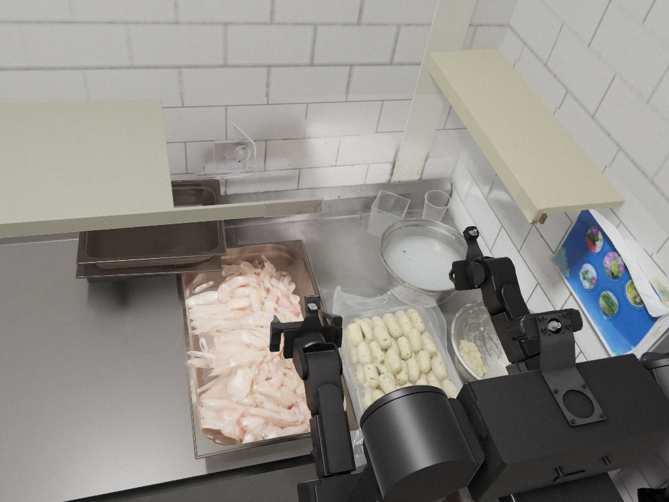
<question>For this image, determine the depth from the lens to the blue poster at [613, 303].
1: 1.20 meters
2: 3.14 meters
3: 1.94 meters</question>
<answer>1</answer>
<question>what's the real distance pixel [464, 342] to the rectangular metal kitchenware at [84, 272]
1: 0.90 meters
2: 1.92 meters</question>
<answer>1</answer>
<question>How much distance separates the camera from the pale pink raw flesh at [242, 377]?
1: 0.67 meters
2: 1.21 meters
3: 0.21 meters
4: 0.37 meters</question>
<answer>2</answer>
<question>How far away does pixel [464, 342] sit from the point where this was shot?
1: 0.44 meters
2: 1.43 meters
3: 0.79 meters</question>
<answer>2</answer>
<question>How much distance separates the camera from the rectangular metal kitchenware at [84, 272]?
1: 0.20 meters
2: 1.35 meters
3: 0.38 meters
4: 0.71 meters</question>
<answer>2</answer>
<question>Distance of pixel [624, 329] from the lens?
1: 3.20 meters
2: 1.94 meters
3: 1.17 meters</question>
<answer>3</answer>
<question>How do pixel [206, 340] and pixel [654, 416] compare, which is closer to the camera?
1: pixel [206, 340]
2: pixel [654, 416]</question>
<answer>2</answer>
